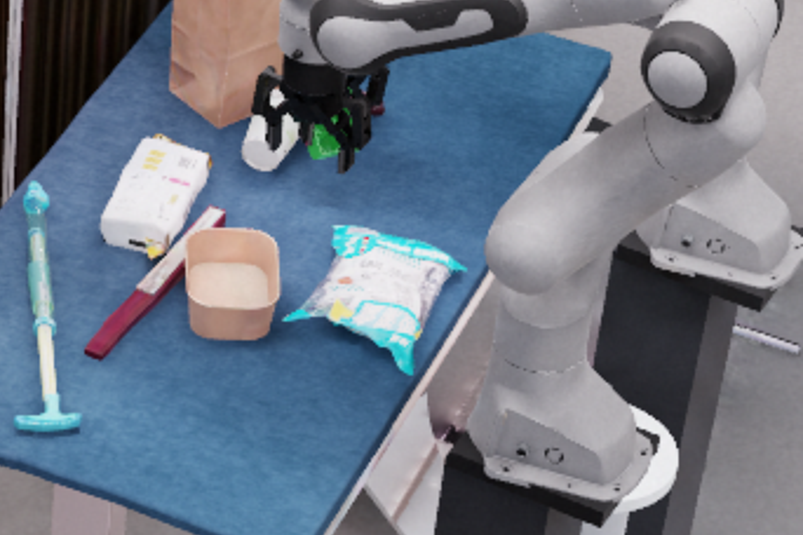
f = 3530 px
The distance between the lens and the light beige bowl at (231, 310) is 14.3 feet.
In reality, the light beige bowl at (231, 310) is 0.4 feet wide.
